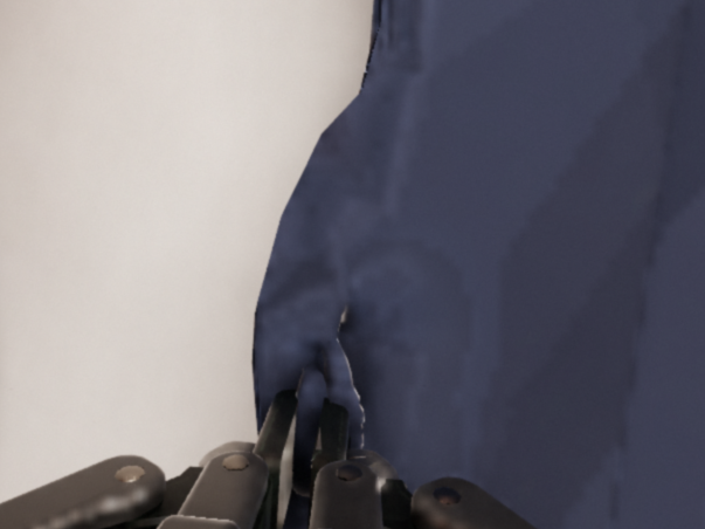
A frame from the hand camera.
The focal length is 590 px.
* **the surface at (x=71, y=282) to the surface at (x=513, y=19) dist:** 17.1 centimetres
* **the surface at (x=96, y=391) to the surface at (x=545, y=315) dist:** 16.0 centimetres
* **the surface at (x=551, y=301) to the surface at (x=686, y=148) dist:** 6.4 centimetres
* **nearest pick (the surface at (x=146, y=386), the surface at (x=551, y=301)):** the surface at (x=551, y=301)
* **the surface at (x=686, y=148) distance from lens:** 17.8 centimetres
* **depth of the surface at (x=513, y=19):** 15.2 centimetres
